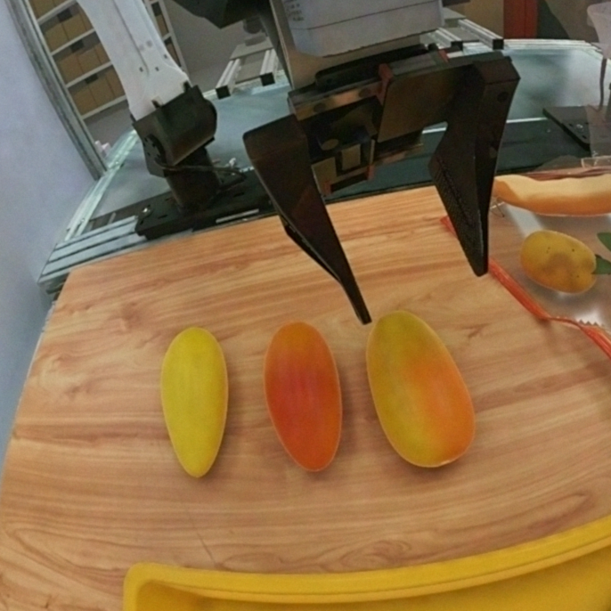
Query: I'd like to know which is nearer the camera: the red orange fake mango at (306, 428) or the yellow fake food at (560, 267).
Result: the red orange fake mango
Query: 2 cm of clearance, enough for the red orange fake mango at (306, 428)? Write 1 for yes and 0 for no.
Result: 0
Query: Give the 3D distance separating the red orange fake mango at (306, 428) and the yellow fake mango at (192, 363). Answer in centimetres.
Result: approximately 10 cm
